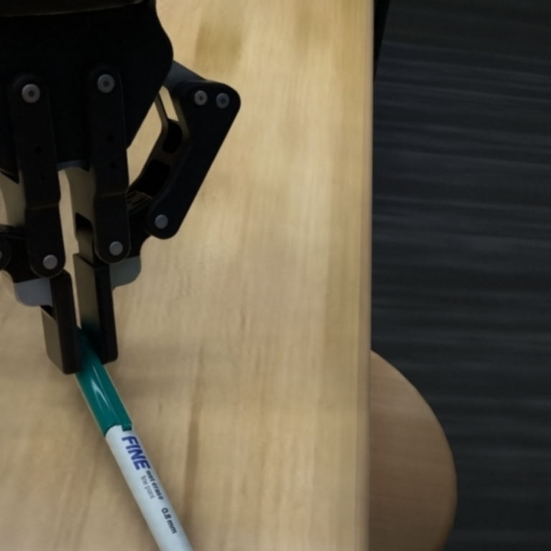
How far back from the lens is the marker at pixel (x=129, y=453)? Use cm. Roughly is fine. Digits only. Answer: 35
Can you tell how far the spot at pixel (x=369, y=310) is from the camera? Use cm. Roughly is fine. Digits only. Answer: 46
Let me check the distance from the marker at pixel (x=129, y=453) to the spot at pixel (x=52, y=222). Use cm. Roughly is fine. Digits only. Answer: 8
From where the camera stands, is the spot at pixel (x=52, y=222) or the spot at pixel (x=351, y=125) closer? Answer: spot at pixel (x=52, y=222)
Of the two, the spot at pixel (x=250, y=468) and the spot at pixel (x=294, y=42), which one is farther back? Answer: spot at pixel (x=294, y=42)
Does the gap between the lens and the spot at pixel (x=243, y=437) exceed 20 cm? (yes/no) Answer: Yes.
